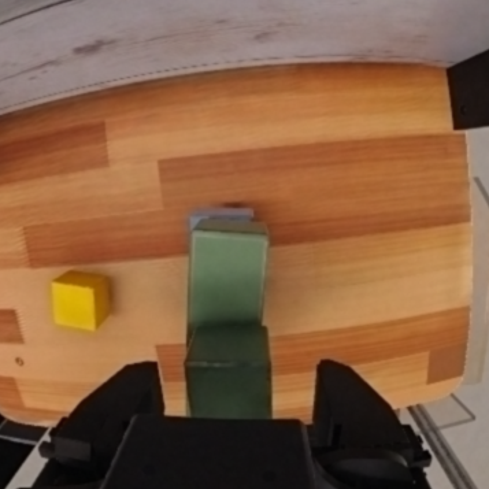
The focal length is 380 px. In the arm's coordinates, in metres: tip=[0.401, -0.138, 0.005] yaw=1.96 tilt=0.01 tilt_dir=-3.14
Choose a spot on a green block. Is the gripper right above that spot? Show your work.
Green block: pixel (236, 280)
Where the gripper would land: (240, 356)
Offset right in the image ≈ -0.002 m
Offset up in the image ≈ 0.033 m
Image right, in the arm's axes = (cos(yaw), sin(yaw)) = (cos(1.96), sin(1.96)) = (-0.379, 0.925)
Image up, in the arm's axes = (-sin(yaw), cos(yaw)) = (-0.925, -0.379)
Move = offset right × image right + offset up × image up = -0.002 × (-0.379, 0.925) + 0.033 × (-0.925, -0.379) = (-0.030, -0.014) m
New position = tip + move = (0.401, -0.138) + (-0.030, -0.014) = (0.371, -0.152) m
Distance to move = √((-0.030)² + (-0.014)²) = 0.033 m
Lined up (within 0.02 m)? 0.033 ≥ 0.02, so no
